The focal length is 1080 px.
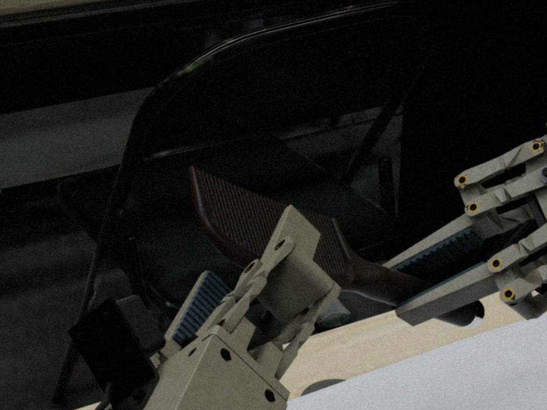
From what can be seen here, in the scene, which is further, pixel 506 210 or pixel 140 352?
pixel 506 210

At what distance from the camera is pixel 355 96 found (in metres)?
1.44

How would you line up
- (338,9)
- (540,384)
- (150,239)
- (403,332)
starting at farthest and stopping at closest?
(150,239)
(338,9)
(403,332)
(540,384)

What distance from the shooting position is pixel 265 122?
137.5cm

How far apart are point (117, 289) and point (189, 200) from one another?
0.63m

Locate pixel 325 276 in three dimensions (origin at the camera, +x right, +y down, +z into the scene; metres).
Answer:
(0.021, 0.029, 0.436)

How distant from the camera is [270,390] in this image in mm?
399

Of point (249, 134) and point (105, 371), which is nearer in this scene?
point (105, 371)

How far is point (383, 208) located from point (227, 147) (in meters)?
0.31

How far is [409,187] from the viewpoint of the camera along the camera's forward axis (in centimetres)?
193.3

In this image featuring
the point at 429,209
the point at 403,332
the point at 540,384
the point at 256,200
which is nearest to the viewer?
the point at 256,200

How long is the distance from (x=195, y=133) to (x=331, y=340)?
47.0 centimetres

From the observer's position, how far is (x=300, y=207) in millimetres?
1591

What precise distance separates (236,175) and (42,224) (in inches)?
35.27

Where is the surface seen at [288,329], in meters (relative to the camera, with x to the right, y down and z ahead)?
(0.006, 0.051, 0.441)

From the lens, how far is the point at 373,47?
1.35 meters

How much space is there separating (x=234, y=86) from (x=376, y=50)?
206 mm

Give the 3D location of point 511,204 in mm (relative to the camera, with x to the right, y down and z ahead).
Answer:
(453, -1, 2044)

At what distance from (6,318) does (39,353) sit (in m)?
0.15

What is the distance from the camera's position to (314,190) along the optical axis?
1639mm

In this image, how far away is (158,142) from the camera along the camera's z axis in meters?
1.30

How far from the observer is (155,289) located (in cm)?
140.0

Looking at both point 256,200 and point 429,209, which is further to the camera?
point 429,209
